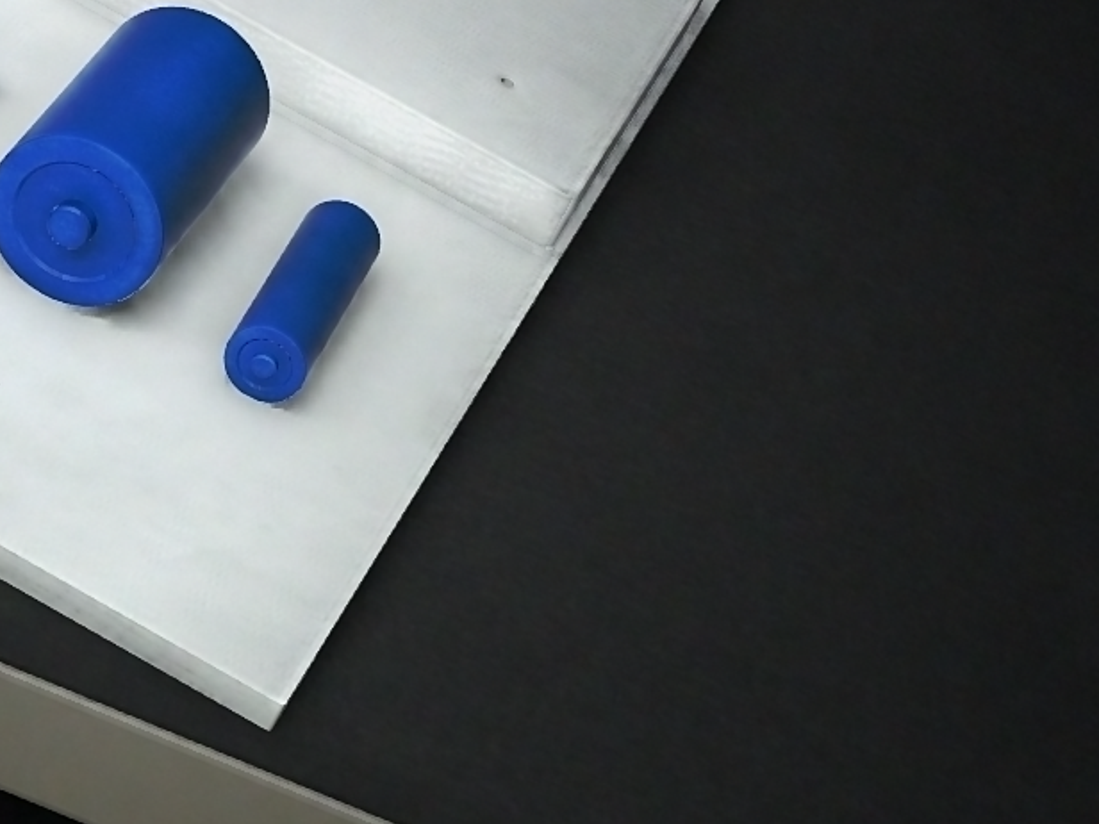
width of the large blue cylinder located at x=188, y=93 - 33 mm.
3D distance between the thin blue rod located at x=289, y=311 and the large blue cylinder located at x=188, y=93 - 43 mm.
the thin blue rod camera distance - 930 mm.
